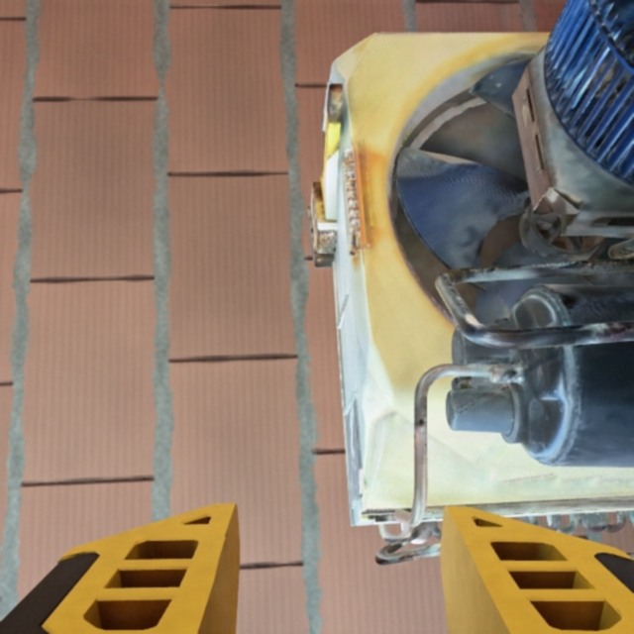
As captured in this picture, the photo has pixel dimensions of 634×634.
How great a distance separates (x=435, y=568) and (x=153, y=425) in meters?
0.455

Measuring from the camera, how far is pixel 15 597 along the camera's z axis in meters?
1.019

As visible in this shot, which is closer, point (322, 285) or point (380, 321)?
point (380, 321)

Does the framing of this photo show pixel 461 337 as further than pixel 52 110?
No

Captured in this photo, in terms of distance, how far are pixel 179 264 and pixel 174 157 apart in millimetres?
178

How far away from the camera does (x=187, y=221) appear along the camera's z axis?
115.7 cm

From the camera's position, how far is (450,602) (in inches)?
5.53

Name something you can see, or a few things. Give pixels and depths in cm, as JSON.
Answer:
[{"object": "dirty brush", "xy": [325, 248], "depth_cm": 70.7}]

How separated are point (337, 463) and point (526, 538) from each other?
3.211 ft

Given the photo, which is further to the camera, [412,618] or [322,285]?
[322,285]

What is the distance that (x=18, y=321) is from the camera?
1103 mm

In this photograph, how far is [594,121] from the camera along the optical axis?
0.462 metres

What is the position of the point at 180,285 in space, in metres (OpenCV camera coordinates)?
(-0.206, -0.047, 1.133)

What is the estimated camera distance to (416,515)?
1.460 ft

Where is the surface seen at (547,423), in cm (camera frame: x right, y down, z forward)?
(13.5, 6.2, 43.8)

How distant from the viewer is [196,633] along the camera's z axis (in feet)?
0.304

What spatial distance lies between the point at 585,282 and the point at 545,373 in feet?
0.720

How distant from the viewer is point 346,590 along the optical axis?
1053mm
